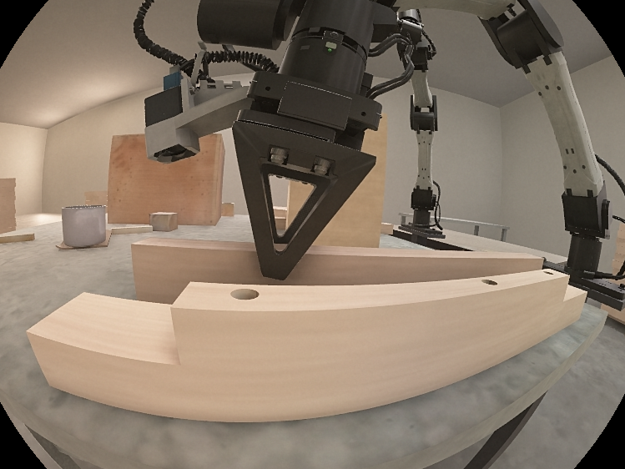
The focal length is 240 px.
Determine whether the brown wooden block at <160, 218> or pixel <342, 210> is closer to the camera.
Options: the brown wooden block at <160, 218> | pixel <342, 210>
pixel <342, 210>
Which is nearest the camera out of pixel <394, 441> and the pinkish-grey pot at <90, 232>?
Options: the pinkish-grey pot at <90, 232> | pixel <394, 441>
pixel <394, 441>
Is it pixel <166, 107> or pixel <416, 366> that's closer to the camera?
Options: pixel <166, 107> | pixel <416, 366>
pixel <416, 366>
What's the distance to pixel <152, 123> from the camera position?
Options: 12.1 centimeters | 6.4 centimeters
12.1 centimeters
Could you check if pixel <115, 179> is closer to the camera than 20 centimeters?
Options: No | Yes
No
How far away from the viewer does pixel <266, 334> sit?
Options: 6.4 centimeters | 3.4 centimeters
6.4 centimeters
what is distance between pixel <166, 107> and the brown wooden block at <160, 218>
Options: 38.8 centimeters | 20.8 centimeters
38.8 centimeters
